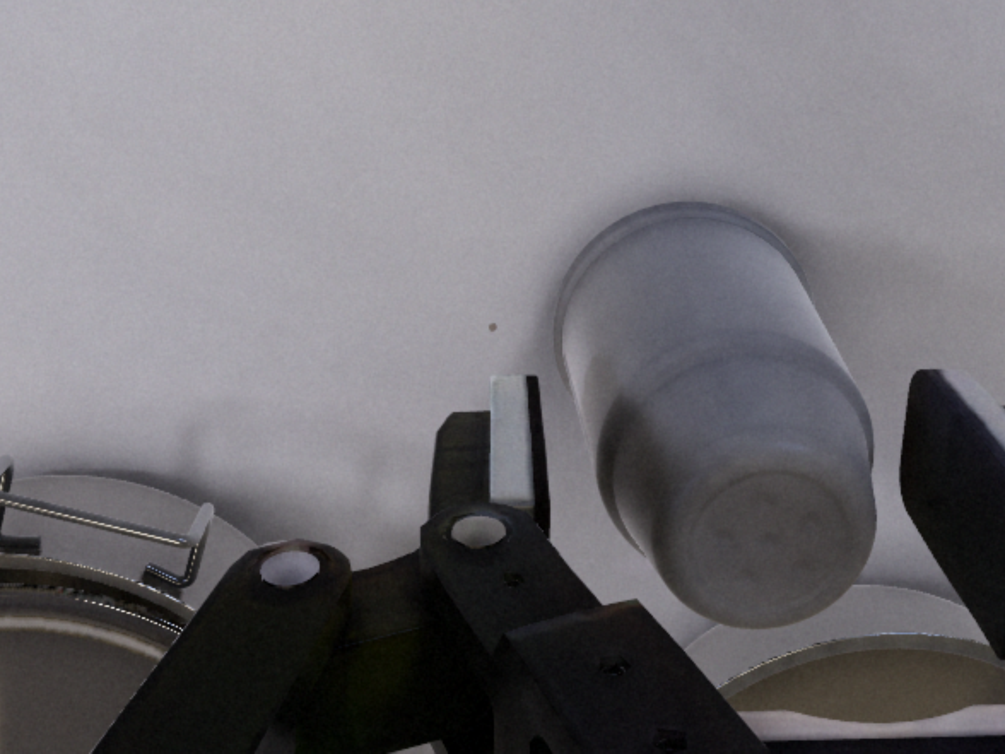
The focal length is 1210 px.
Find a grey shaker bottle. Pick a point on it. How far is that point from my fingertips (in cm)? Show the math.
Where the fingertips would meet: pixel (715, 423), depth: about 17.2 cm
Grey shaker bottle: pixel (747, 471), depth: about 14.3 cm
Forward = object depth - fingertip depth = 14.3 - 17.2 = -2.9 cm
Right of the fingertips: about 0.0 cm
Down from the fingertips: about 0.2 cm
Distance = sqrt(forward^2 + right^2 + down^2) = sqrt((-2.9)^2 + 0.0^2 + 0.2^2) = 2.9 cm
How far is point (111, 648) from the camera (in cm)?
18.6
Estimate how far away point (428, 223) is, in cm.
20.6
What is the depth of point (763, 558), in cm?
14.7
